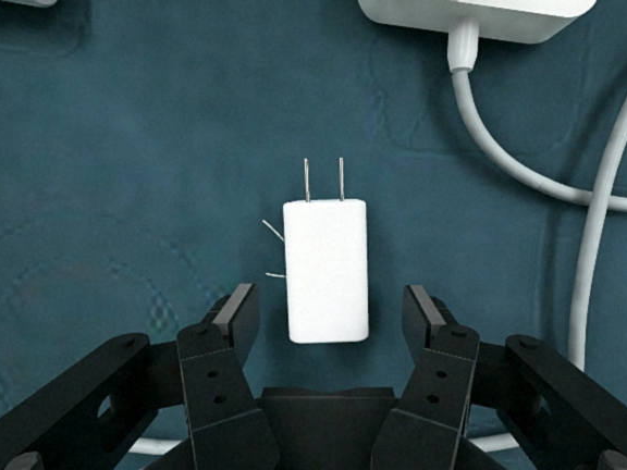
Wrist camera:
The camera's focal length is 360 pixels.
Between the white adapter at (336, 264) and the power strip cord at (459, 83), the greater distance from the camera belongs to the power strip cord.
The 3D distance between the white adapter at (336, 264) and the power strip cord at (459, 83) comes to 9 centimetres.
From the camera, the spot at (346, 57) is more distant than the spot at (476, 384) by 6 centimetres.
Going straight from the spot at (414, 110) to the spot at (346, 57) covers 4 centimetres.
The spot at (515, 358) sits 9 centimetres from the camera.
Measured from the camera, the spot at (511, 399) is 10 centimetres away.
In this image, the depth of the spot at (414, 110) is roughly 16 centimetres.
